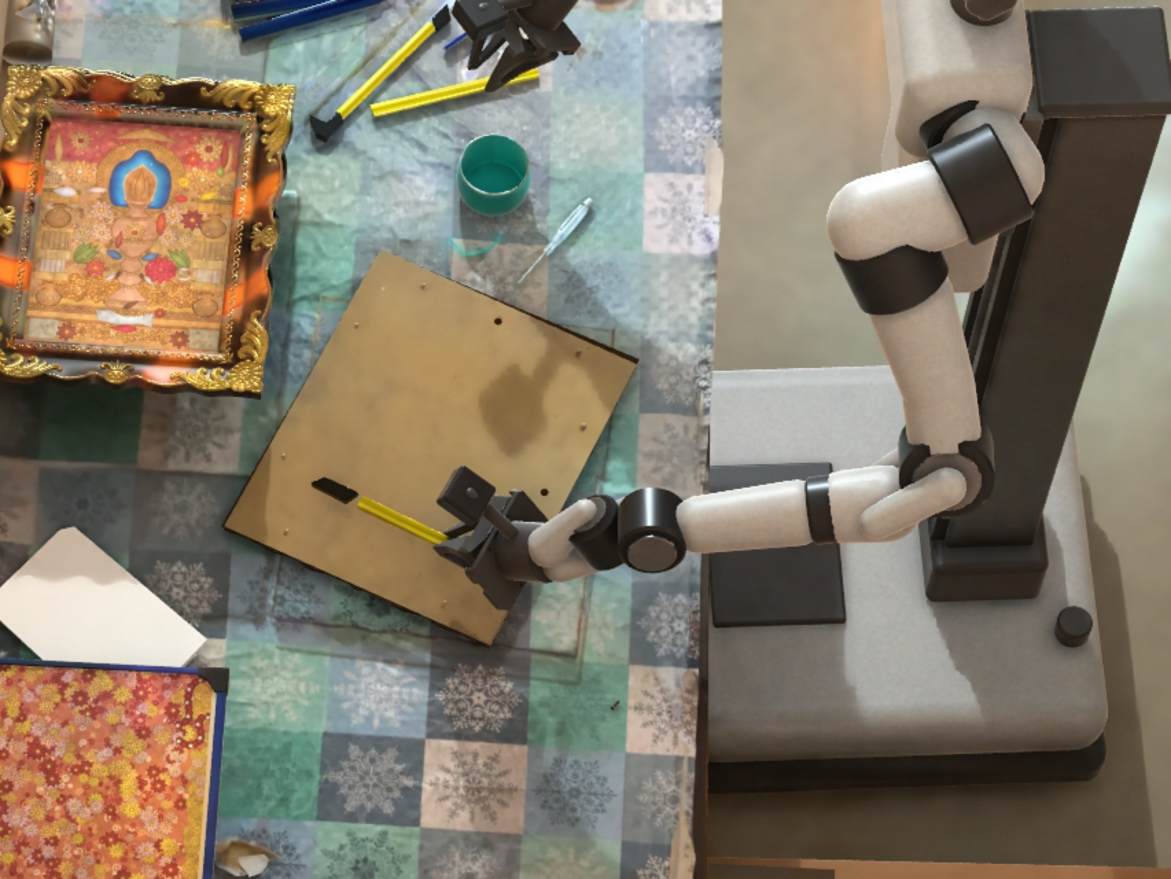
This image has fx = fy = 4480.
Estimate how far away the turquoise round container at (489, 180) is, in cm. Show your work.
Actual size ~ 8.4 cm
Edges: (493, 134), (493, 215)
Size in the image = 215 - 134 = 81 px
Distance = focal length * actual size / size in the image = 4480 * 8.4 / 81 = 464.6 cm
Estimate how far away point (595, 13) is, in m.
4.726
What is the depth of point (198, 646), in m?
4.372
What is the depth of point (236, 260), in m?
4.458
